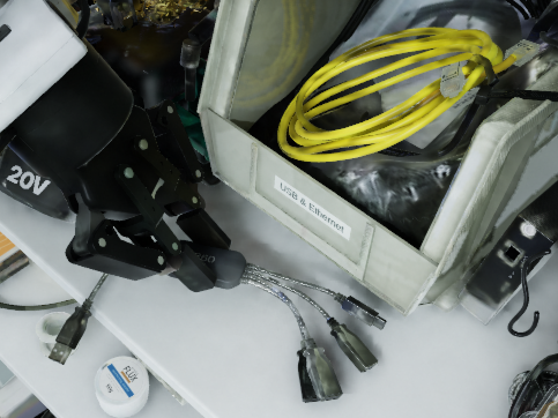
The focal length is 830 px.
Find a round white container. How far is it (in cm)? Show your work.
Position in the image: (123, 401)
Opposite edges: (121, 355), (121, 417)
Size in the image = 417 − 355 = 62 px
Physical size ≈ 6.5 cm
Distance = focal length × physical size ÷ size in the image = 830 × 6.5 ÷ 62 = 87.0 cm
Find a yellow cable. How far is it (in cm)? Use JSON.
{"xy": [429, 107], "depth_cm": 48.7}
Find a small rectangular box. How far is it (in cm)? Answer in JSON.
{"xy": [508, 275], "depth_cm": 53.9}
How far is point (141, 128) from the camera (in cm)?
52.2
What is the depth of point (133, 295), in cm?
58.2
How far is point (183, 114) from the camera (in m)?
0.644
